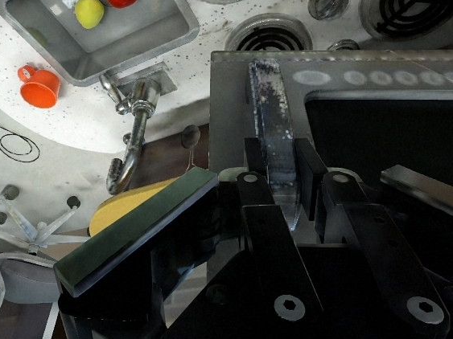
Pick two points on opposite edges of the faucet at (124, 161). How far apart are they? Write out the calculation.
Physical size ≈ 12.8 cm
Edges: (109, 193), (147, 115)
Size in pixels = √((147 - 109)² + (193 - 115)²) = 87 px
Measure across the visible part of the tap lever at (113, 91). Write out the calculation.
Physical size ≈ 7.5 cm
Edges: (103, 73), (126, 114)
Size in pixels = √((126 - 103)² + (114 - 73)²) = 47 px
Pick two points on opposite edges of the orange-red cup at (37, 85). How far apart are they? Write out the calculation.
Physical size ≈ 6.2 cm
Edges: (32, 105), (41, 70)
Size in pixels = √((41 - 32)² + (105 - 70)²) = 36 px
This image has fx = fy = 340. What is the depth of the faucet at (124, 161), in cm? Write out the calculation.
Depth = focal length · physical size / size in pixels = 340 · 12.8 / 87 = 50.0 cm
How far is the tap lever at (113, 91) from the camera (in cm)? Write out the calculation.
Depth = focal length · physical size / size in pixels = 340 · 7.5 / 47 = 54.3 cm
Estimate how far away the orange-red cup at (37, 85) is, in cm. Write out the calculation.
Depth = focal length · physical size / size in pixels = 340 · 6.2 / 36 = 58.6 cm
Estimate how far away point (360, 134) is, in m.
0.210
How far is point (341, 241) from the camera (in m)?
0.098
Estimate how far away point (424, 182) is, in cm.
10.8
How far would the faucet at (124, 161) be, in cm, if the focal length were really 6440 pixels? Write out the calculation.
Depth = focal length · physical size / size in pixels = 6440 · 12.8 / 87 = 947.5 cm
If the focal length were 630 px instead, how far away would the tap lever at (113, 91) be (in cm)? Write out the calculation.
Depth = focal length · physical size / size in pixels = 630 · 7.5 / 47 = 100.5 cm
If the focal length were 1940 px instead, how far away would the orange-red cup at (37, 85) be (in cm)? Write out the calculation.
Depth = focal length · physical size / size in pixels = 1940 · 6.2 / 36 = 334.1 cm
